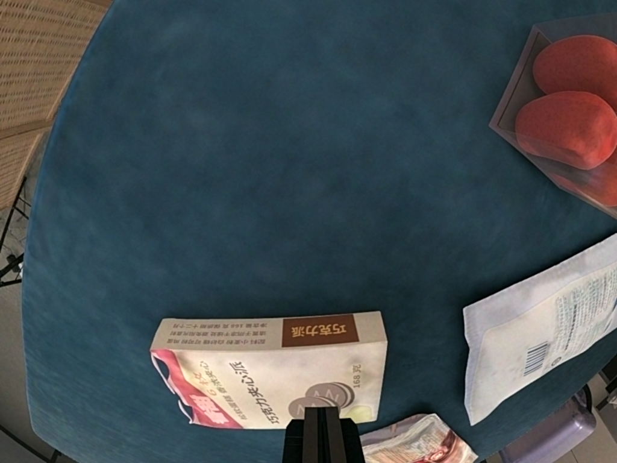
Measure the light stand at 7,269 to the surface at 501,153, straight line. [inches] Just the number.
47
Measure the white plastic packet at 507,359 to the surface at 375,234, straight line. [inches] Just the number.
7
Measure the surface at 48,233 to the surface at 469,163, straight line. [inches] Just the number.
12
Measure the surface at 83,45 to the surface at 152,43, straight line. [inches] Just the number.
38
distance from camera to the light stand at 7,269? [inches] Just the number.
25
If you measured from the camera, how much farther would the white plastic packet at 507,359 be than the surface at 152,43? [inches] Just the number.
3
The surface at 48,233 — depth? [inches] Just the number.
7
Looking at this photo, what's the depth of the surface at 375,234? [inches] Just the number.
7
